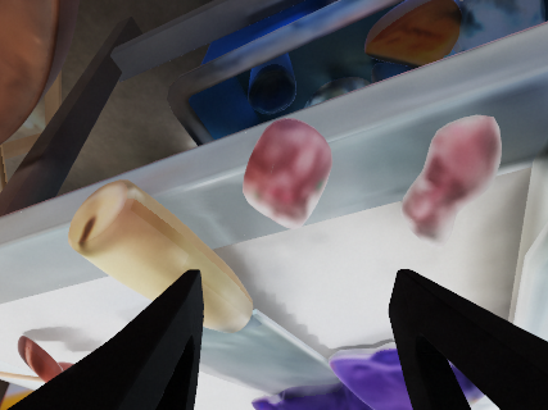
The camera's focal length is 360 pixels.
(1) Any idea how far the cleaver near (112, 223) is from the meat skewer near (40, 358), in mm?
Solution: 166 mm
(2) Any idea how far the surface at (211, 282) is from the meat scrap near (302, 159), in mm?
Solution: 67 mm
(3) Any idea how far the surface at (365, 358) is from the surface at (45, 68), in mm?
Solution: 308 mm
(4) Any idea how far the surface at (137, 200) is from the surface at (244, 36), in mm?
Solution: 449 mm
